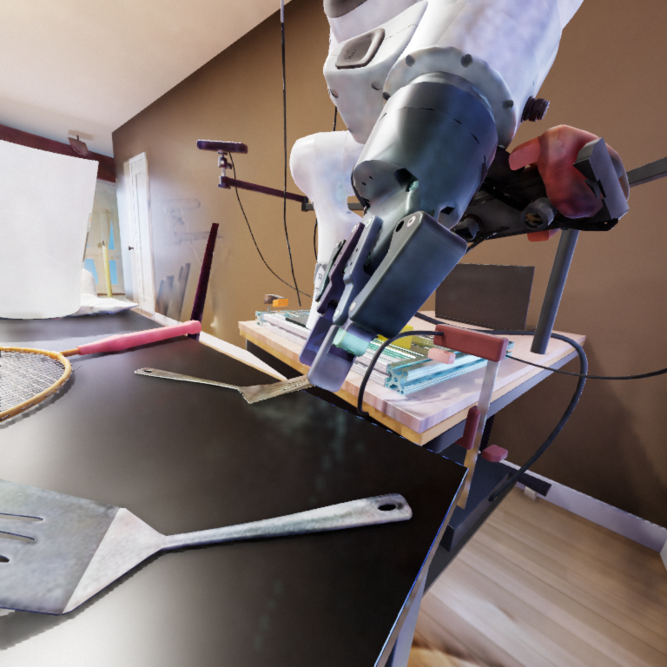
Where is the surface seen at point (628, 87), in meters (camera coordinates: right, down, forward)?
(1.007, -0.841, 0.935)

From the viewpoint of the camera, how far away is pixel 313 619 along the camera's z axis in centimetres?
12.9

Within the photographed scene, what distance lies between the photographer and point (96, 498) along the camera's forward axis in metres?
0.181

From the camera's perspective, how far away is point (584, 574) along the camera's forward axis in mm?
915

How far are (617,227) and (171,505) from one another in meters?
1.482

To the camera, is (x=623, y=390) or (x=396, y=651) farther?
(x=623, y=390)

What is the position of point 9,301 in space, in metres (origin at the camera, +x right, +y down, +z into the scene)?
(-0.629, -0.061, 0.531)

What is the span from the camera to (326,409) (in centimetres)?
32.1

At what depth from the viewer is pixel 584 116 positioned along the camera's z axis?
1008 mm

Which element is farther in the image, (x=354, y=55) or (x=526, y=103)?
(x=354, y=55)

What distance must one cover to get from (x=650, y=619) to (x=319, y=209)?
1.473 m

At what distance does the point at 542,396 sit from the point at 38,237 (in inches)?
66.29

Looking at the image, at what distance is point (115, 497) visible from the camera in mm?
182

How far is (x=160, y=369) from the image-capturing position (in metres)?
0.387

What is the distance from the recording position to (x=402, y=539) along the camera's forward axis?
0.563 feet

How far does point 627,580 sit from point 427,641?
0.758m

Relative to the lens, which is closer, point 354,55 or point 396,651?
point 354,55
